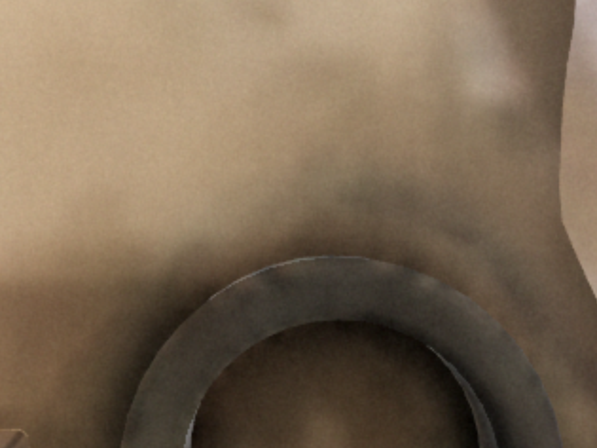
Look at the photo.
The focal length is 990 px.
What's the 3D distance the dark metal ring at <273, 300> to pixel <368, 249>? Answer in cm. Round it. -> 2
How far do you reckon pixel <353, 426> is from pixel <558, 63>? Answer in cm. Round it. -> 5
Determine whether the dark metal ring at <273, 300> is located at a distance greater than 20 centimetres from the camera. True or false? -> False
Report the depth value at pixel <353, 426>. Answer in cm. Round it. -> 12
the depth at pixel <548, 386>? Answer in cm. Round it. -> 12
Depth reading at pixel <558, 63>? Answer in cm. Round it. -> 12
Camera-to-pixel <36, 74> range? Answer in cm. Round it. -> 12
